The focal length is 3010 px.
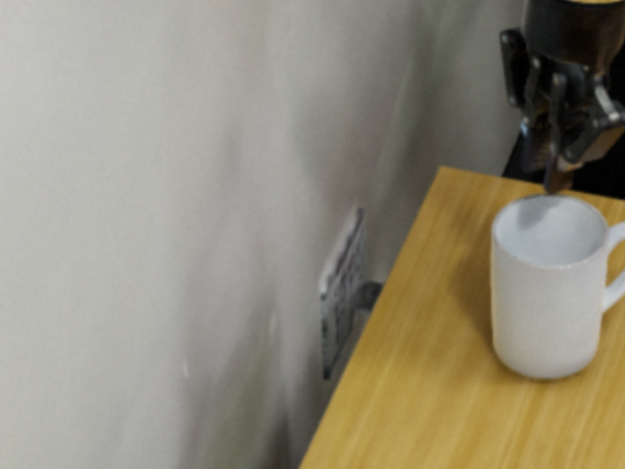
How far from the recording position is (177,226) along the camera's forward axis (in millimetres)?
2374

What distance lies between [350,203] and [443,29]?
13.38 inches

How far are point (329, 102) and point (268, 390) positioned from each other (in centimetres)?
27.1

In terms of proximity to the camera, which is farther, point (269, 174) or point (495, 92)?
point (495, 92)

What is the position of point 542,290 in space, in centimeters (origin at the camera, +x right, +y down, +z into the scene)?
(17.4, 4.3, 227.7)

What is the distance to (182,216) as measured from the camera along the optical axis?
7.814 ft

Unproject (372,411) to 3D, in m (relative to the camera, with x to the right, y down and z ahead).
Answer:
(0.047, 0.137, 2.322)

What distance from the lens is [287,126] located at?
2639 millimetres

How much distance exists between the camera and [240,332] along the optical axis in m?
2.607

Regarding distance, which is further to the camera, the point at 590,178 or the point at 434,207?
the point at 590,178

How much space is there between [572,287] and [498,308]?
2.78 inches

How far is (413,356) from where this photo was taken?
236.8 centimetres

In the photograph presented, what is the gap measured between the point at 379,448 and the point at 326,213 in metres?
0.566

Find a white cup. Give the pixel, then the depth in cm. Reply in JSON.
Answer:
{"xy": [558, 302], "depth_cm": 228.4}

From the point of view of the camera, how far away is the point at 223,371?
257.4cm

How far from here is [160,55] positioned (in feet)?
7.398

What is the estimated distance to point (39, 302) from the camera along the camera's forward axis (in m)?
2.087

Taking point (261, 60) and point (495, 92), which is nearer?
point (261, 60)
